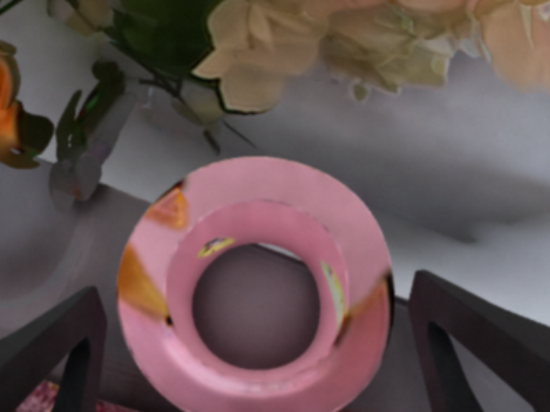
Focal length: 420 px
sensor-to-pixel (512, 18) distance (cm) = 9.2
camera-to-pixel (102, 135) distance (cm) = 16.8
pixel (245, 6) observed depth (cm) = 12.4
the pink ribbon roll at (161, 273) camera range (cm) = 10.4
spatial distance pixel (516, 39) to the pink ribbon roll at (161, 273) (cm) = 11.1
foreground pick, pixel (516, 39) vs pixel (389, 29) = pixel (516, 39)
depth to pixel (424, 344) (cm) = 10.5
